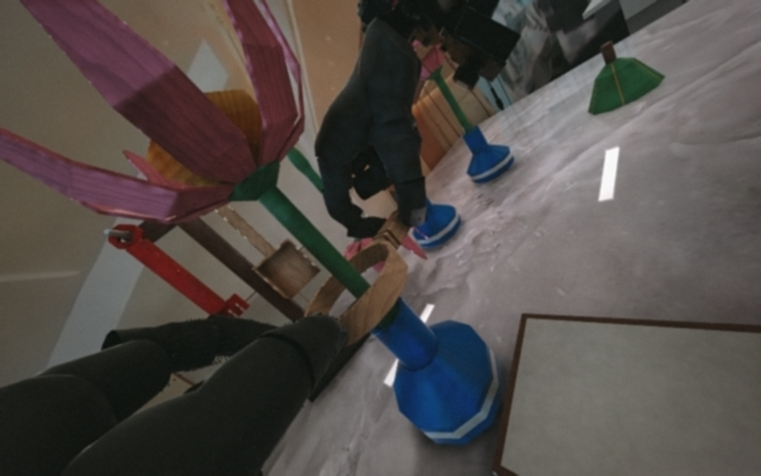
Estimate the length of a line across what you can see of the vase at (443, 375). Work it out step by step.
True size: about 9.4 cm
Edges: (386, 326), (493, 419)
Apparent size = sqrt((493 - 386)^2 + (419 - 326)^2) = 142 px
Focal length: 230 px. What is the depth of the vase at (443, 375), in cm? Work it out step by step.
Distance from the camera = focal length * true size / apparent size = 230 * 9.4 / 142 = 15.2 cm
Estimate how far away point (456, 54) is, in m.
0.16
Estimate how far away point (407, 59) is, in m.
0.14
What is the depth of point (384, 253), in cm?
17.0
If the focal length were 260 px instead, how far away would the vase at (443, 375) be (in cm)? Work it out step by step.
Distance from the camera = focal length * true size / apparent size = 260 * 9.4 / 142 = 17.2 cm
